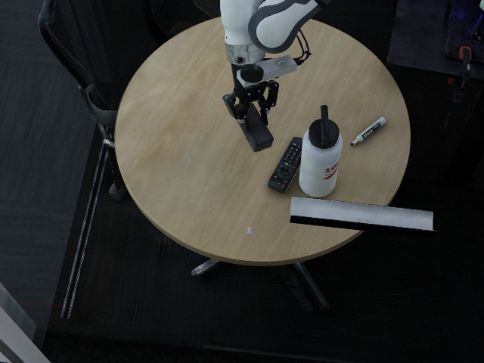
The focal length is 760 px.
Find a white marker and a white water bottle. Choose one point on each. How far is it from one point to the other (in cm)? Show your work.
White marker: at (367, 133), depth ≈ 194.8 cm
White water bottle: at (312, 182), depth ≈ 181.8 cm
Offset in the image plane ≈ 19.6 cm
Depth offset = 194.8 - 181.8 = 13.0 cm
Total distance = √(offset in the image plane² + depth offset²) = √(19.6² + 13.0²) = 23.5 cm
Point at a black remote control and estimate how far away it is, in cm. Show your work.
Location: (294, 152)
Opposite edges: (280, 160), (297, 169)
Apparent size = √((297 - 280)² + (169 - 160)²) = 19 px
True size ≈ 5.0 cm
Depth = focal length · true size / apparent size = 760 · 5.0 / 19 = 200.0 cm
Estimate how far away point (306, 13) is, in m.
1.543
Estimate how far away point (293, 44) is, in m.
2.108
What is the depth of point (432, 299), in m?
2.455
